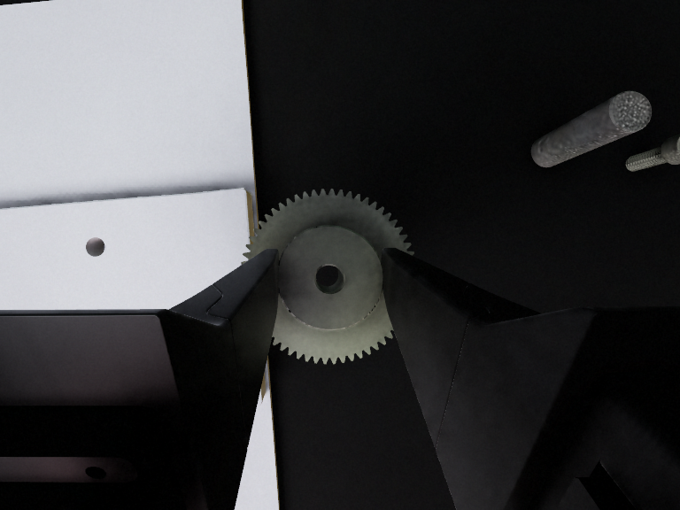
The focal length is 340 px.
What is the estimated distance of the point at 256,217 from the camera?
173 mm

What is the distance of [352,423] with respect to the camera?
18.2 centimetres

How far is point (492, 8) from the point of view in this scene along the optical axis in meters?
0.193

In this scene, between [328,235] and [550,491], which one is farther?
[328,235]

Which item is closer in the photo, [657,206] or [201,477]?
[201,477]

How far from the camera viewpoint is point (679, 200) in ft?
0.657

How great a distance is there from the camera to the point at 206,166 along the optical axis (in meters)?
0.170

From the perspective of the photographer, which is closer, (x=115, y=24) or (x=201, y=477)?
(x=201, y=477)

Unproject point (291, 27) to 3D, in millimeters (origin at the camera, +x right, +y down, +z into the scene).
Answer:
(-28, -123, 182)

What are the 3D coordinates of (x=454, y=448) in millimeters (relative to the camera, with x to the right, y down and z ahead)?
(23, 40, 73)

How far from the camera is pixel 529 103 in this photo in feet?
0.636

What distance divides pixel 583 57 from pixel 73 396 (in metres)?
0.257

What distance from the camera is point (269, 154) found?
18.0 cm

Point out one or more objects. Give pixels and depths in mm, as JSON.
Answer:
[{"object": "small grey fastener", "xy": [677, 153], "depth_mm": 170}, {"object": "large grey gear", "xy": [358, 300], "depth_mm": 111}, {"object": "larger grey peg", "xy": [620, 121], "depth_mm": 144}]

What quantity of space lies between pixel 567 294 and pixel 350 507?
16.0 cm

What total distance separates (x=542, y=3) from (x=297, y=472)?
0.282 meters

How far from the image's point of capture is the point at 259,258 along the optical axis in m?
0.096

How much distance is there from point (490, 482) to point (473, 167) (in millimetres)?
160
